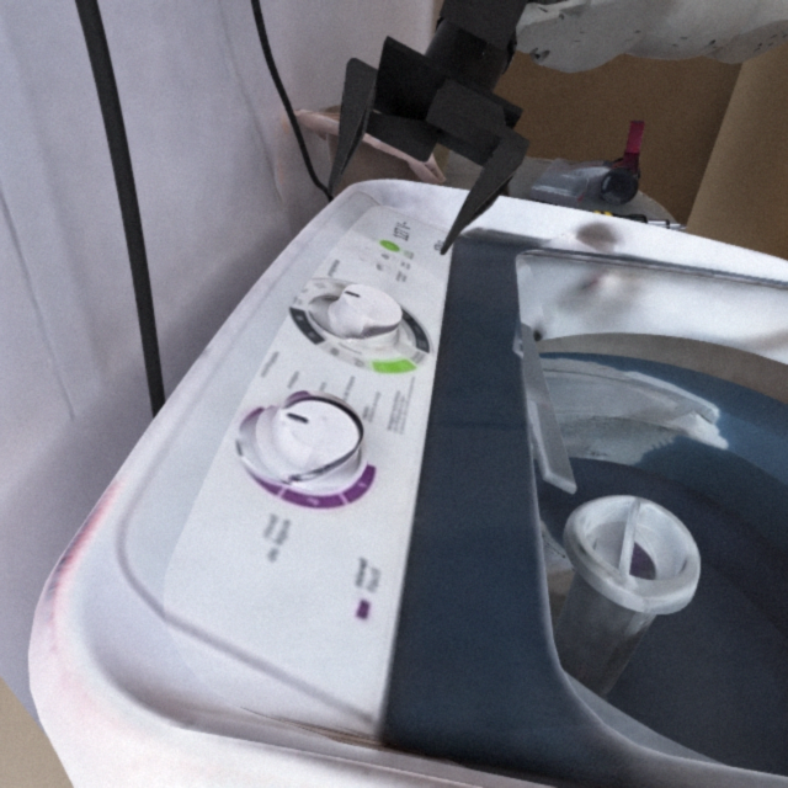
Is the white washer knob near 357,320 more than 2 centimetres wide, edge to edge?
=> yes
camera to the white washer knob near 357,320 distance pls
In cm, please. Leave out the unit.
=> 37.2
